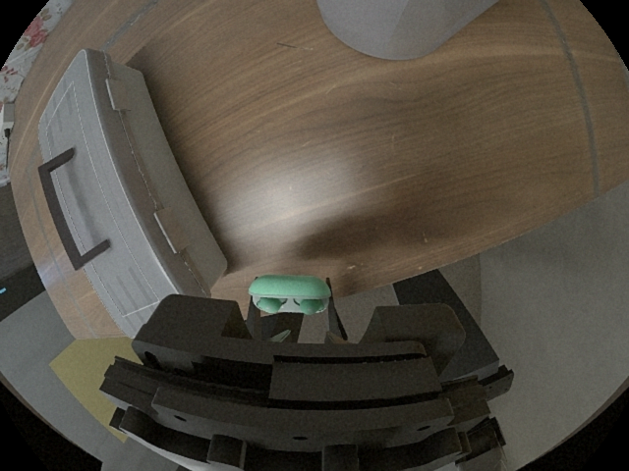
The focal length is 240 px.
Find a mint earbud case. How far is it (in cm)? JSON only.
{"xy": [302, 289], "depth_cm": 16.1}
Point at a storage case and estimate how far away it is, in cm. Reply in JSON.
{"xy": [147, 208], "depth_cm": 17.1}
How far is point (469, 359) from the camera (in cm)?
32.8
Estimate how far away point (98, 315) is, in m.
0.364
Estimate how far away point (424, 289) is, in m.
0.574
